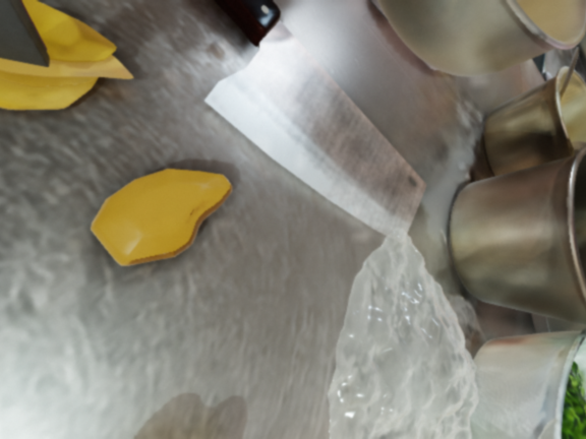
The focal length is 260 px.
I need to know which is nearer the camera, point x=178, y=216 or the crumpled clear plastic wrap near x=400, y=370. Reply in plain English.
=> In the comparison between point x=178, y=216 and the crumpled clear plastic wrap near x=400, y=370, the closer to the camera is point x=178, y=216.
What distance separates the steel cleaver near x=365, y=165 from the camera in cm? A rough figure will do. Reply in plain English.
=> From where the picture was taken, the steel cleaver near x=365, y=165 is about 21 cm away.
Check whether the distance from the camera to point x=370, y=146 exceeds 50 cm. True or false?
=> false
Of point x=384, y=160 and point x=534, y=116, which lies nearer to the camera? Reply in plain English.
=> Depth-wise, of point x=384, y=160 and point x=534, y=116, the nearer is point x=384, y=160.
I'd like the distance from the camera to point x=385, y=163. Give it in cm. A rough figure will do. Reply in plain English.
=> In camera coordinates, point x=385, y=163 has a depth of 22 cm.
Is point x=540, y=206 at less than 40 cm from the camera? True or false?
=> true
How far is point x=217, y=93 from me, looking through this camera in cm? A rough figure will do. Reply in plain English.
=> In camera coordinates, point x=217, y=93 has a depth of 16 cm.
